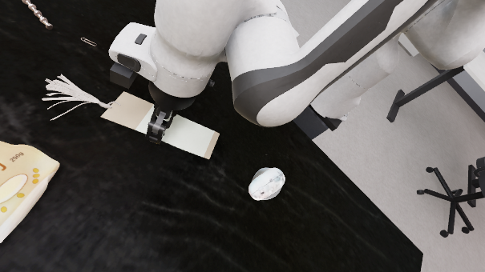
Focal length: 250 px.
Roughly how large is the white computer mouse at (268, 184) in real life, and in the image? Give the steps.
Real size ≈ 6.9 cm
Opposite edges: (253, 177), (279, 190)
Size in pixels = √((279 − 253)² + (190 − 177)²) = 29 px
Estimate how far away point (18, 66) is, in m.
0.429
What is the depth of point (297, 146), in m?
0.663
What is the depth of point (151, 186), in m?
0.451
